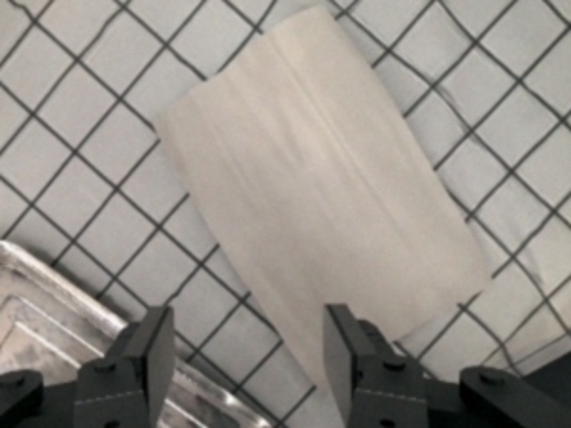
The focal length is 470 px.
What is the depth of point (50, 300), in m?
0.322
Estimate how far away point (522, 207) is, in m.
0.307
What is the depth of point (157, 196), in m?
0.316
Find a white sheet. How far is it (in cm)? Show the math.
Location: (403, 252)
Edges: (232, 60), (411, 331)
Apparent span = sqrt((411 - 232)^2 + (331 - 60)^2) = 325 px
Actual span ≈ 21.5 cm
Distance from the camera = focal length * actual span / apparent span = 470 * 21.5 / 325 = 31.1 cm
